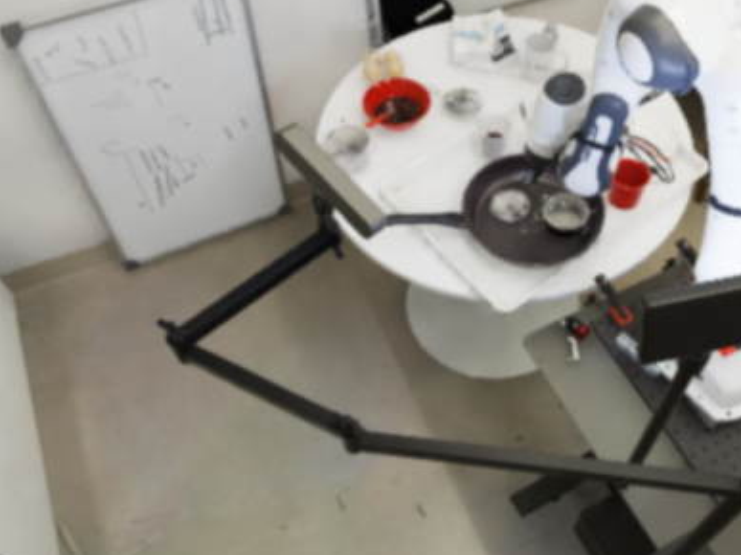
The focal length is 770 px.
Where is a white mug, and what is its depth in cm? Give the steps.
Position in the image: (538, 44)
Endpoints: (522, 58), (570, 58)
Span in pixels = 570 − 522 = 48 px
Actual span ≈ 12.1 cm
Distance = focal length × actual span / span in pixels = 770 × 12.1 / 48 = 194.1 cm
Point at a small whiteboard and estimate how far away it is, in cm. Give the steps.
Position in the image: (142, 77)
Endpoints: (61, 149), (267, 93)
Span in pixels = √((267 − 61)² + (149 − 93)²) = 213 px
Actual span ≈ 57.0 cm
Distance = focal length × actual span / span in pixels = 770 × 57.0 / 213 = 206.1 cm
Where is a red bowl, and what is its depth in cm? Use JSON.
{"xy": [389, 87], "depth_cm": 188.1}
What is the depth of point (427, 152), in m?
1.826
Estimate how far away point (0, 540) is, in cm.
172.0
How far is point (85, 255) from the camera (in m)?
2.458
